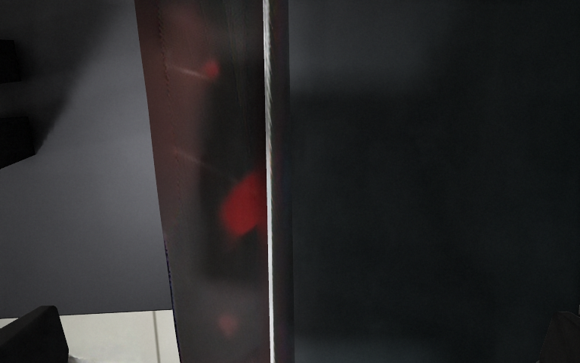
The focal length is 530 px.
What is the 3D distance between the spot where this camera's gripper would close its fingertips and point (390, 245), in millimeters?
43

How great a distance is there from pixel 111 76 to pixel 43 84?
0.09m

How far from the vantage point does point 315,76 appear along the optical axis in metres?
0.13

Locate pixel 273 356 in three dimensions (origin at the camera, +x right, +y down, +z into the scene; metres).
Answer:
(-0.005, 0.054, 0.164)

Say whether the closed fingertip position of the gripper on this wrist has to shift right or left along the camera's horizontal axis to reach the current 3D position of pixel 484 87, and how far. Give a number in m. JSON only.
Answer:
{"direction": "right", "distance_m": 0.046}

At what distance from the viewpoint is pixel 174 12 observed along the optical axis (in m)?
0.15

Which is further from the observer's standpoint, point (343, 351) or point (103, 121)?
point (103, 121)

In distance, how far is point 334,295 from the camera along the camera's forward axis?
145mm

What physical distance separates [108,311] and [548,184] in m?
0.70

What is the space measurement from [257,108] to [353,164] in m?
0.04

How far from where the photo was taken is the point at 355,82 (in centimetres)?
13.0

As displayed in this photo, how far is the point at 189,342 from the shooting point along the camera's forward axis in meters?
0.18

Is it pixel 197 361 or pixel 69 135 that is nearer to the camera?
pixel 197 361

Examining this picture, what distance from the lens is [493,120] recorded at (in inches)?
5.21

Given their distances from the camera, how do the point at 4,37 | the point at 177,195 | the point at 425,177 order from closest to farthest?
1. the point at 425,177
2. the point at 177,195
3. the point at 4,37

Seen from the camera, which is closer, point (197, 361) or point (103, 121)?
point (197, 361)

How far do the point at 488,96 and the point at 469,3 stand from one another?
0.02 m

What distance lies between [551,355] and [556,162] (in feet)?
0.17

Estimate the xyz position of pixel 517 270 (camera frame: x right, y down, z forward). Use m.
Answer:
(0.062, 0.024, 0.142)

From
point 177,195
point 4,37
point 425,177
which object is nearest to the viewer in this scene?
point 425,177

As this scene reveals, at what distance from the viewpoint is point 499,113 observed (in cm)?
13.2

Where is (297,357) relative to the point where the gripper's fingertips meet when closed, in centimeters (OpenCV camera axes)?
(0.0, 1.9, 4.2)

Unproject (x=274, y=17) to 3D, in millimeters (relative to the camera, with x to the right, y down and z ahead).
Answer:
(-4, -42, 133)

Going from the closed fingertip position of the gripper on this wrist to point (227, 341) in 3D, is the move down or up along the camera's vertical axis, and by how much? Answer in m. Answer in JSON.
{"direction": "down", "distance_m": 0.023}

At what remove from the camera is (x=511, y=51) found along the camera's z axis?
0.420ft

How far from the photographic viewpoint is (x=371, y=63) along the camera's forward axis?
5.08 inches

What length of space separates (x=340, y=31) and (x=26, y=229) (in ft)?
2.27
